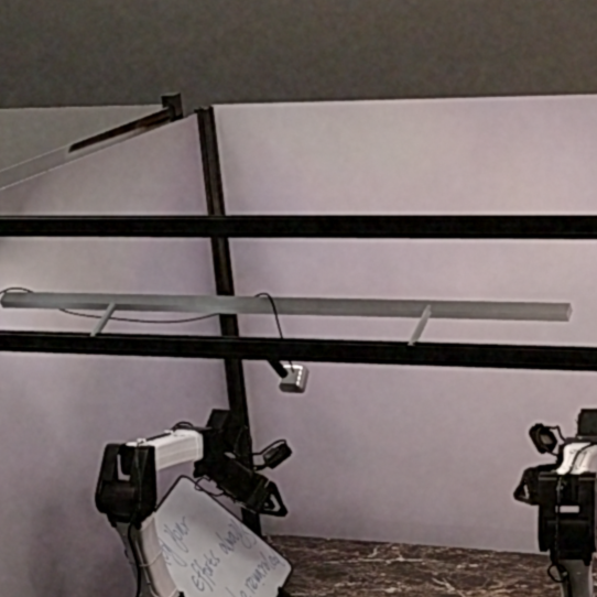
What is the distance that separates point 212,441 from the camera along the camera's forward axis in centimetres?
382.5

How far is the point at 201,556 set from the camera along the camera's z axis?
13.108ft

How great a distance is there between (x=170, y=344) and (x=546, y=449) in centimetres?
75.4

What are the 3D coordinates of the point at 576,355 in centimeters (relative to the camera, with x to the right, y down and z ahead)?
(40.0, 8.2, 298.6)

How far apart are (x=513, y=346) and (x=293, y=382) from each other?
1.313 feet

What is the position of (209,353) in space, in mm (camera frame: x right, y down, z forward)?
(-139, 85, 3248)

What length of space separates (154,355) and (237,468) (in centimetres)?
66.7

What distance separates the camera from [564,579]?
3300mm

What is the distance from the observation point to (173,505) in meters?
4.085

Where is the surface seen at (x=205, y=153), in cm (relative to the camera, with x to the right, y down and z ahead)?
(-19.4, -30.2, 432.9)

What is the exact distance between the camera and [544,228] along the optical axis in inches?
116.76

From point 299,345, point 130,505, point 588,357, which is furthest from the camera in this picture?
point 130,505

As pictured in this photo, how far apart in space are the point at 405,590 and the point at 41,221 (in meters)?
1.228

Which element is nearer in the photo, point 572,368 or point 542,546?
point 572,368

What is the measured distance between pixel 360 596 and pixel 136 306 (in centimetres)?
99.2

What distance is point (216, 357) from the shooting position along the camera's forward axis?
3.244 meters

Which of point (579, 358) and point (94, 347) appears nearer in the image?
point (579, 358)

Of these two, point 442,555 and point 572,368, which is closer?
point 572,368

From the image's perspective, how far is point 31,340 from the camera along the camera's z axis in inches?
133.32

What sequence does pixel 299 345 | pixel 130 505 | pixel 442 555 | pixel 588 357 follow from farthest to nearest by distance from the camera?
pixel 442 555 → pixel 130 505 → pixel 299 345 → pixel 588 357

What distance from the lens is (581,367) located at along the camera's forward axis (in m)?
2.988

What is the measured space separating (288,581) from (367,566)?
6.61 inches

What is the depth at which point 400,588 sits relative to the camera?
4.121 metres
